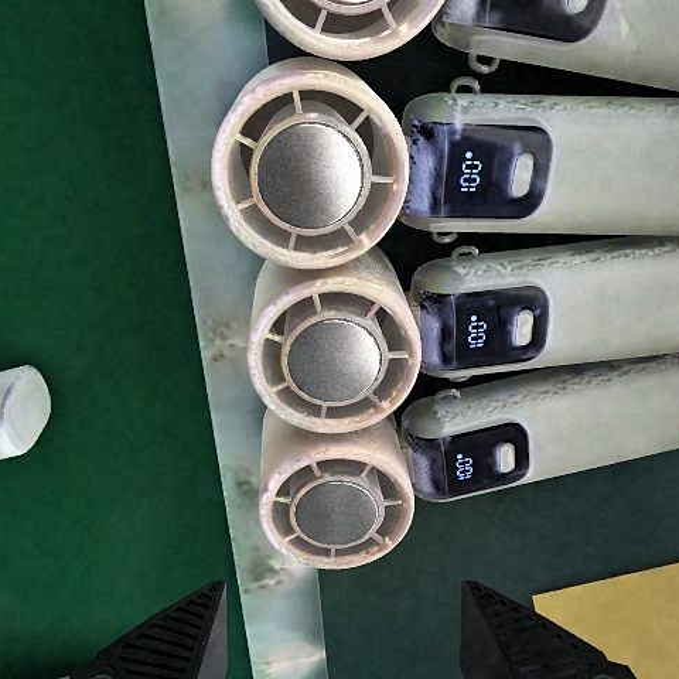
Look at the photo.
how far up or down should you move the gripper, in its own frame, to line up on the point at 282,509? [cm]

Up by 1.4cm.

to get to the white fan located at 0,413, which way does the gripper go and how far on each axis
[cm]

Left by 12.3cm / up by 5.2cm / forward by 4.7cm.

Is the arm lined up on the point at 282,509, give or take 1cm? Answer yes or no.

No.

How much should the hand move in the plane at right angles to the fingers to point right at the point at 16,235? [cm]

Left by 12.4cm / up by 11.7cm.

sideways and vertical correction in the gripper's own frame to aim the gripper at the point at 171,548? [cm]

Left by 7.8cm / down by 3.1cm.

